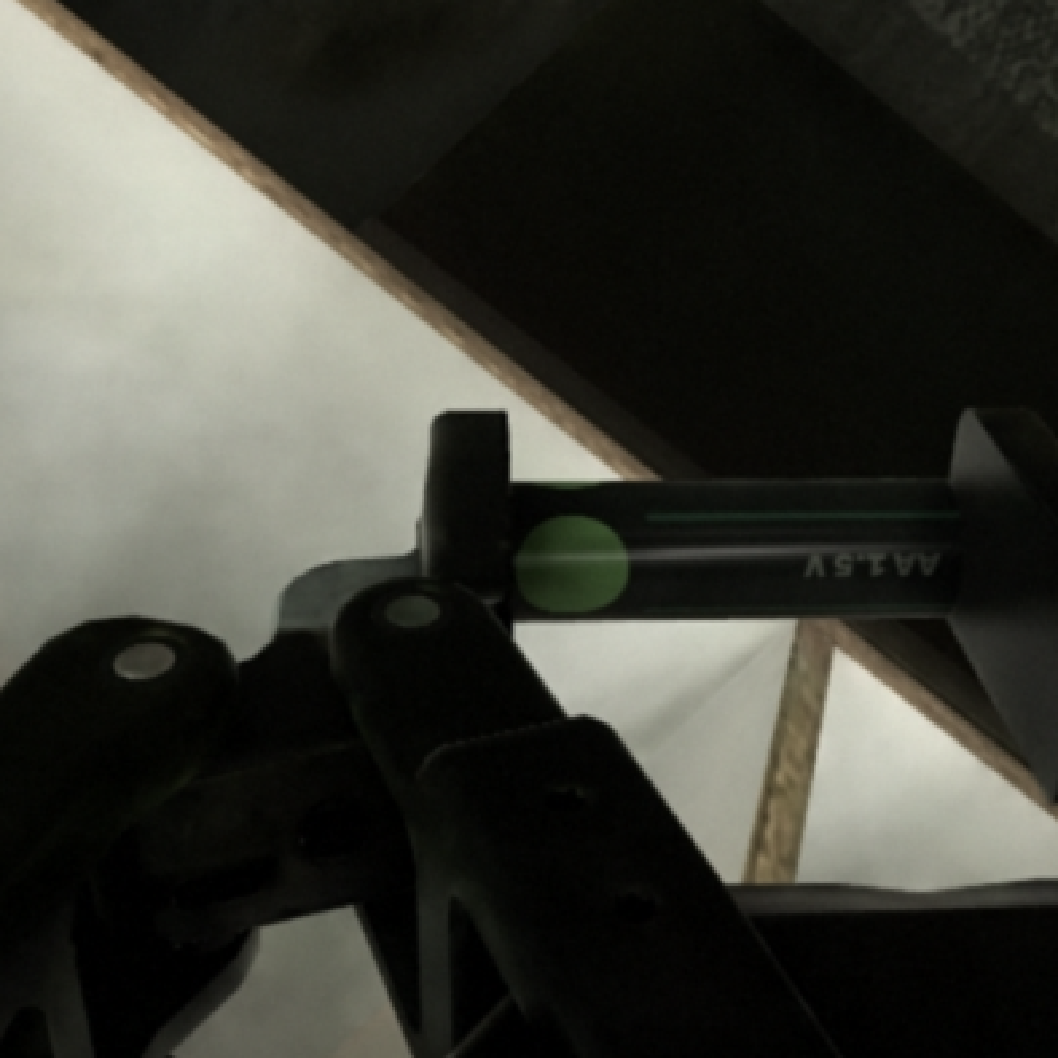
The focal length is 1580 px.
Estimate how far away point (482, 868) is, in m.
0.08
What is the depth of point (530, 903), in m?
0.08
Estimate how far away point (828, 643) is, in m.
0.41
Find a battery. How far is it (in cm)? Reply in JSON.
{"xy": [718, 546], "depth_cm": 15.4}
